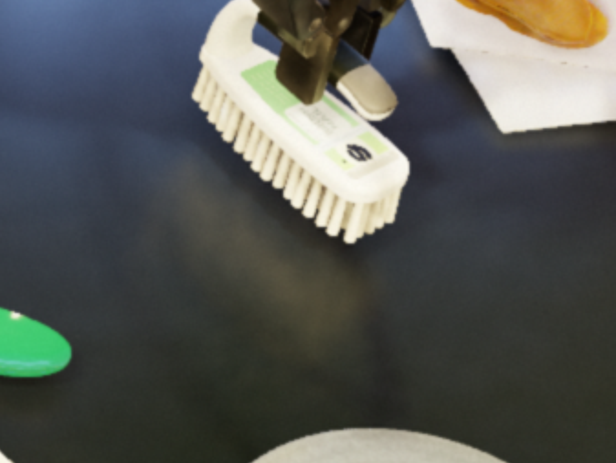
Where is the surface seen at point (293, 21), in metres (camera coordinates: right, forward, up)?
(-0.005, 0.907, 0.079)

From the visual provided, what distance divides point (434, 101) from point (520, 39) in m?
0.064

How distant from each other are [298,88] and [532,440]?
16.9 centimetres

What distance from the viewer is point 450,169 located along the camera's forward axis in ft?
3.475

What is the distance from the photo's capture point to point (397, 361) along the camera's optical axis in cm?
95.6

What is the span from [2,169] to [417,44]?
0.232 meters

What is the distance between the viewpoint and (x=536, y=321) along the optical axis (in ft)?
3.265

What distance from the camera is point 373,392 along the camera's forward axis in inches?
36.97

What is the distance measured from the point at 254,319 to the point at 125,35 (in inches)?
7.13

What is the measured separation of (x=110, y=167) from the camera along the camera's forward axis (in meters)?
1.004

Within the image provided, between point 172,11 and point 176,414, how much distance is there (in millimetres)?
256

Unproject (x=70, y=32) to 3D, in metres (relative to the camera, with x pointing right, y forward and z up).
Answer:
(-0.104, 1.067, 0.088)

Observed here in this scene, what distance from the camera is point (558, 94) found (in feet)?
3.642

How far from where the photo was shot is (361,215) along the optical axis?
3.189 feet

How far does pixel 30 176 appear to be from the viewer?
3.238ft

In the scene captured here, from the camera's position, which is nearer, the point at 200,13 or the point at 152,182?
the point at 152,182

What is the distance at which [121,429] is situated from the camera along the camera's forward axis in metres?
0.892

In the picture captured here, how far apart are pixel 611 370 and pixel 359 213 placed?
12.3cm

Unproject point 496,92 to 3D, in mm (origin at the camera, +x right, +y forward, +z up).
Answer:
(86, 1099, 64)
